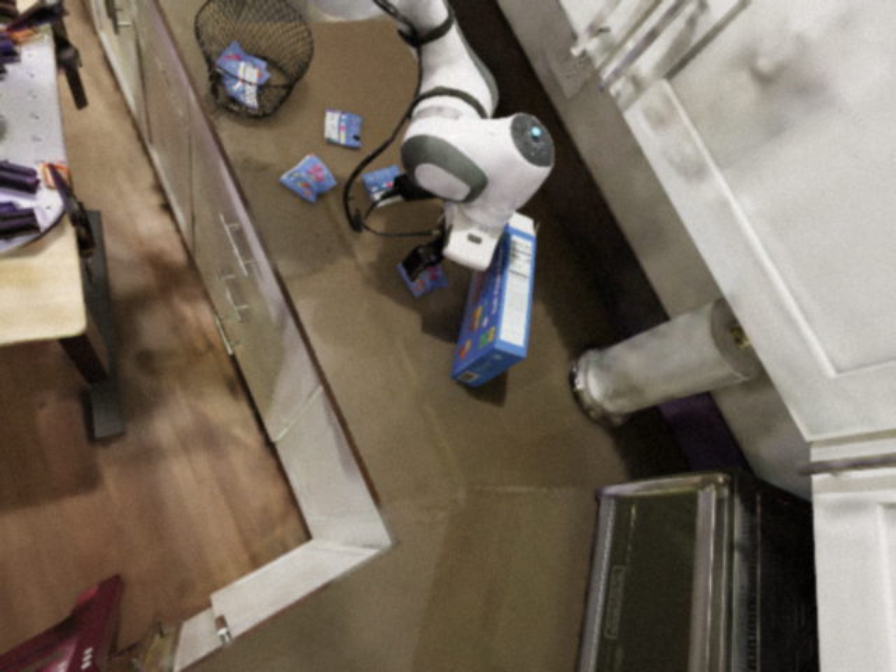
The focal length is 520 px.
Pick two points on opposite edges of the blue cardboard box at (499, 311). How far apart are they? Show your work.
Real size: about 27.9 cm
Endpoints: (484, 382), (520, 215)
Apparent size = sqrt((520 - 484)^2 + (382 - 215)^2) = 171 px
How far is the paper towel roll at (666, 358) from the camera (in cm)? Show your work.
Real size: about 12.3 cm
Endpoints: (653, 327), (684, 397)
Apparent size = sqrt((684 - 653)^2 + (397 - 327)^2) = 77 px
Distance = focal length * real size / apparent size = 520 * 12.3 / 77 = 83.1 cm
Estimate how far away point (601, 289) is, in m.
1.103
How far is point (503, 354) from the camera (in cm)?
77.4
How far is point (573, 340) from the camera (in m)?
1.041
